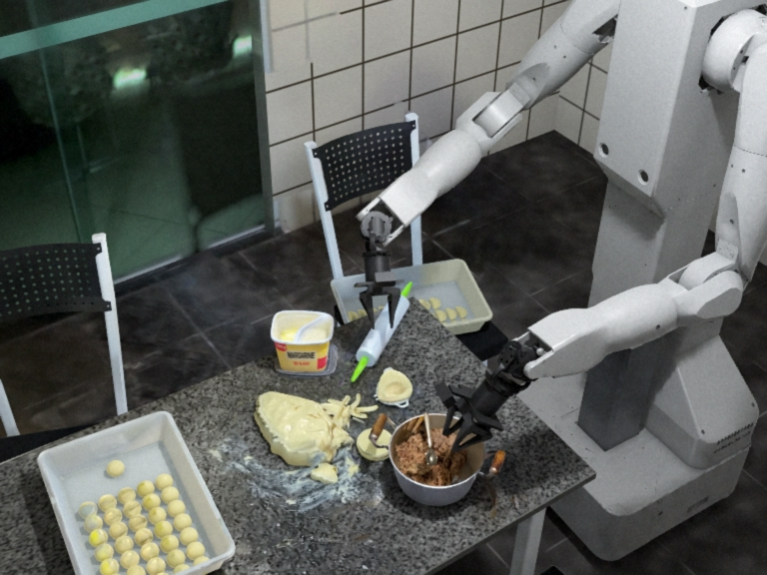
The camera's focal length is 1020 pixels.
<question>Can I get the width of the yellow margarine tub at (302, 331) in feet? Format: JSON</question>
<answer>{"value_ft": 0.4}</answer>
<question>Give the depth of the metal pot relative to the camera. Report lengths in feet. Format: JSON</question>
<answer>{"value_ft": 6.7}</answer>
